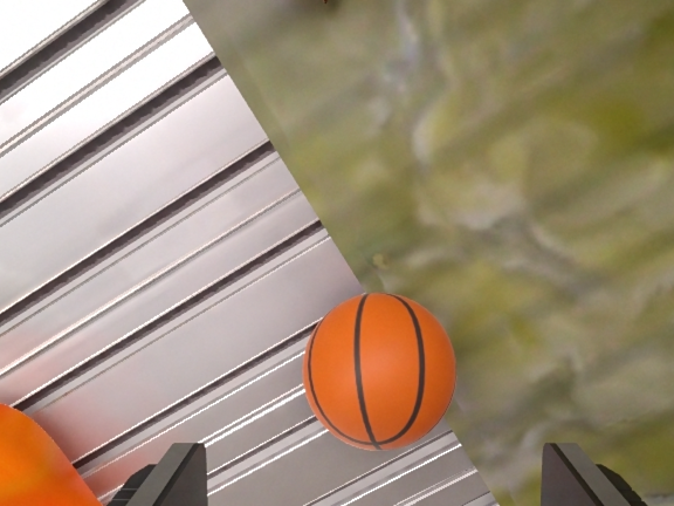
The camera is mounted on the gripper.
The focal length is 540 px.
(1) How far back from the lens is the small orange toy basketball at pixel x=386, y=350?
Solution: Approx. 19.0 cm.
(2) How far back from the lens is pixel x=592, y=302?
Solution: Approx. 23.7 cm.
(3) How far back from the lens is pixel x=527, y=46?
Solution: Approx. 21.3 cm.
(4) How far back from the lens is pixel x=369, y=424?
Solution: Approx. 19.1 cm.
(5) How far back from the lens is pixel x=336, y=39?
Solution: Approx. 21.7 cm.
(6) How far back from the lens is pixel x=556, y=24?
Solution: Approx. 21.0 cm.
